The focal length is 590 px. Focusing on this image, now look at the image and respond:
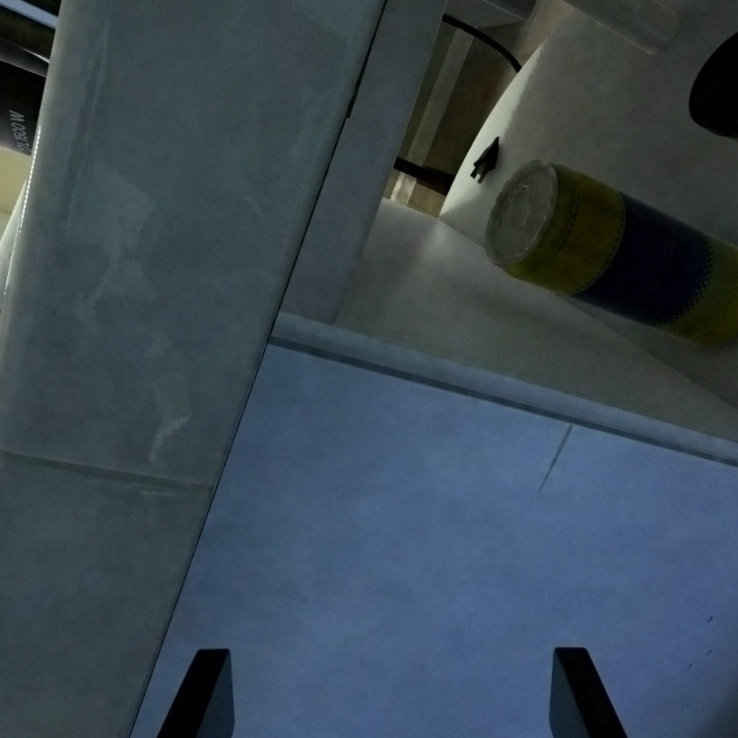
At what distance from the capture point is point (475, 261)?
466 millimetres

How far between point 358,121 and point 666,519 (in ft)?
0.66

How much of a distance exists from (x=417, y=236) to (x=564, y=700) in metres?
0.39

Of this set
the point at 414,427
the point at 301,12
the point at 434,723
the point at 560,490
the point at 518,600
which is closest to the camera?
the point at 301,12

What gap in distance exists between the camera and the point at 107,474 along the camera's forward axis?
167 mm

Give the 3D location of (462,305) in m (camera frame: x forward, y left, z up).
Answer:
(0.277, -0.045, 0.030)

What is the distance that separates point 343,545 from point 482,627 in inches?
3.17

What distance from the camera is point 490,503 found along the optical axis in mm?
216

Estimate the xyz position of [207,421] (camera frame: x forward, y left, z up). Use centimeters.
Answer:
(16.7, 4.5, -1.4)

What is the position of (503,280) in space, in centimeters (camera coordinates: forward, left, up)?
(42.4, -9.9, 6.5)

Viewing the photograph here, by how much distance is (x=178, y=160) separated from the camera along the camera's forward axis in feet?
0.45

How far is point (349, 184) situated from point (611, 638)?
237 millimetres

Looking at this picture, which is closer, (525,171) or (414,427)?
(414,427)

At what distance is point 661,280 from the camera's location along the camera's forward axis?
0.905 feet

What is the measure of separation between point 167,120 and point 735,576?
0.30 m

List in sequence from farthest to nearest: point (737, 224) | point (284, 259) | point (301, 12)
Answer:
point (737, 224) → point (284, 259) → point (301, 12)

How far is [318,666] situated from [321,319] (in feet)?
0.47

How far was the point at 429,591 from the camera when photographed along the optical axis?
0.751 feet

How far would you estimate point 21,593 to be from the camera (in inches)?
6.96

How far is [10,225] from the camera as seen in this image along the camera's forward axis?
41.3cm

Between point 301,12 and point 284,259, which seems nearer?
point 301,12

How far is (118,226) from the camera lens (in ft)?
0.46

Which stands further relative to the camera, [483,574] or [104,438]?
[483,574]
